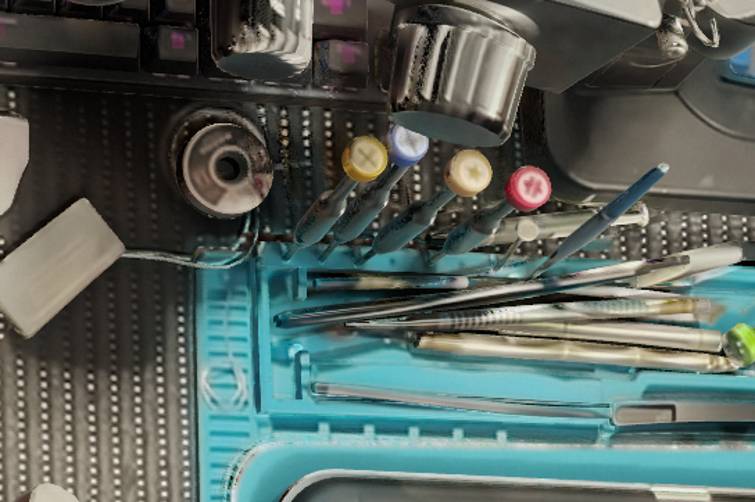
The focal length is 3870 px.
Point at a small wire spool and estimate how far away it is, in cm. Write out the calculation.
Pixel: (222, 186)
Opposite edges: (190, 137), (257, 204)
Size in the image = sqrt((257 - 190)^2 + (204 - 137)^2) = 95 px
Physical size ≈ 3.7 cm
Depth = focal length * physical size / size in the image = 3870 * 3.7 / 95 = 150.7 cm
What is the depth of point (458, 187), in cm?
144.9
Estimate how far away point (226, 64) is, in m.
1.271
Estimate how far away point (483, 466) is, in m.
1.554
